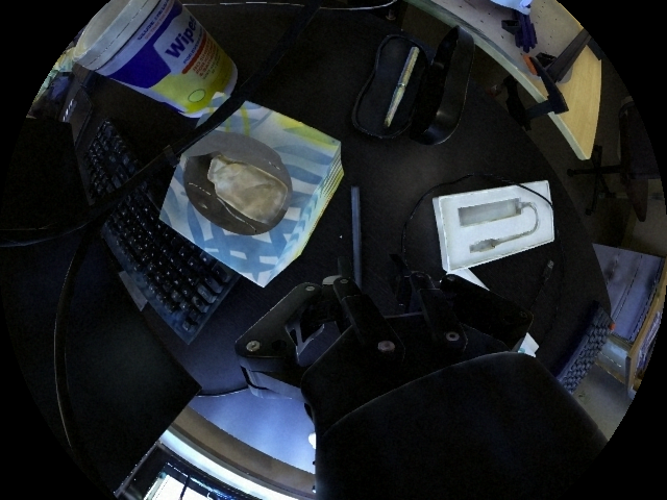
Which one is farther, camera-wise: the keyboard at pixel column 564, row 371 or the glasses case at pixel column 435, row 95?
the keyboard

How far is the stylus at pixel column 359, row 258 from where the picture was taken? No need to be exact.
11 inches

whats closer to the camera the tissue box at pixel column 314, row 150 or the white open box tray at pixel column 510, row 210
the tissue box

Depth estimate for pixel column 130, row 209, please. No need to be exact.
10 inches

